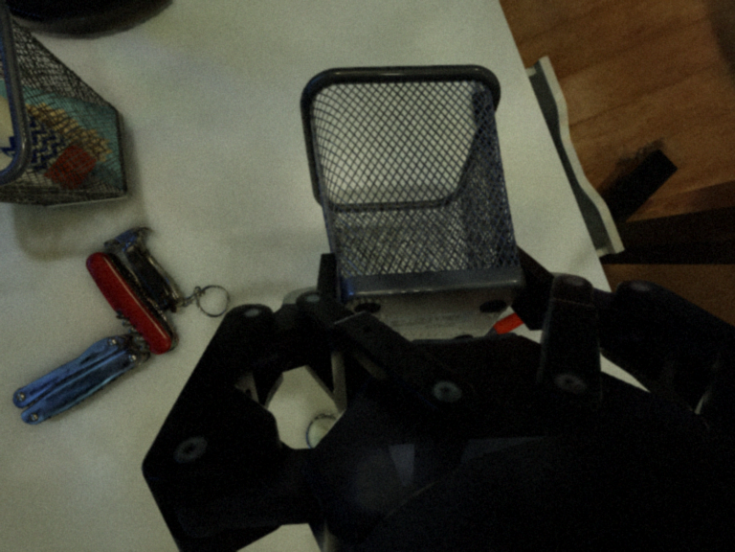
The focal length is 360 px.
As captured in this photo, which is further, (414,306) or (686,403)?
(414,306)

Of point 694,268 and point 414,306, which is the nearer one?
point 414,306

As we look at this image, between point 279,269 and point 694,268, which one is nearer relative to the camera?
point 279,269

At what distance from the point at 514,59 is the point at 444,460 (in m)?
0.33

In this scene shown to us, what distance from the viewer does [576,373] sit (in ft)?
0.25

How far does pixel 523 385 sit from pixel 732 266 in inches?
56.35

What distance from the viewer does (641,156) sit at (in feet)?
3.45

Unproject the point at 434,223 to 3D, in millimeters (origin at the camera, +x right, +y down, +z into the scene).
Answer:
(26, -20, 140)

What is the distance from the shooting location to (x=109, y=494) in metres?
0.29

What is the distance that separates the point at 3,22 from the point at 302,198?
0.18 m

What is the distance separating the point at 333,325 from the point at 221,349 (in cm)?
2.9

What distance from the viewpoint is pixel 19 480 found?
0.946 ft

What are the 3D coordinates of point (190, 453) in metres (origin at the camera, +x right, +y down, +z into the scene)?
(-0.032, 0.032, 0.067)

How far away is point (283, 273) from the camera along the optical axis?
0.29m

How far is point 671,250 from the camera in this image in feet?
2.02

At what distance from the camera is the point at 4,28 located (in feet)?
0.58

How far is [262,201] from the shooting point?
0.29 m
